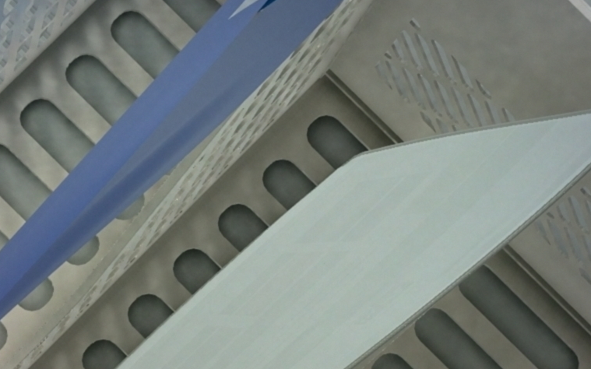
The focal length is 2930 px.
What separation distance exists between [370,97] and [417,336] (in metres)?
0.09

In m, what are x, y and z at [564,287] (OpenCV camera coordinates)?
(0.101, 0.039, 1.099)

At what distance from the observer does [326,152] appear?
112.2cm

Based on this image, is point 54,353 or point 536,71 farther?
point 54,353

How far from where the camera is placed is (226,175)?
1111 mm

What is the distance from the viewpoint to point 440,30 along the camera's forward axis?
0.97 m

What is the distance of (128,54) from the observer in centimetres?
111.3

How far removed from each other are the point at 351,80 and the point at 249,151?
1.89 inches

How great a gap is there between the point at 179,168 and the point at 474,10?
110 mm

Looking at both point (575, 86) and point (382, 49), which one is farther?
point (382, 49)

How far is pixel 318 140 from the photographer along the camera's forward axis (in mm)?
1122

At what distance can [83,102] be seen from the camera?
1.11 m

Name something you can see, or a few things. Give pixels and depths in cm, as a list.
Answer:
- blue folder [107,174]: 74.5 cm
- document folder [324,249]: 98.3 cm

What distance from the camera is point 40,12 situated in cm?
101.9

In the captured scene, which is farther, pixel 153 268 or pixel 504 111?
pixel 153 268

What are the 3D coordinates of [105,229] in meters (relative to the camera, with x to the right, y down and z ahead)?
(-0.071, 0.017, 1.102)

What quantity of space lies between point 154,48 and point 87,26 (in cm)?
2.7

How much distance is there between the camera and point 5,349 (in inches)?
42.90
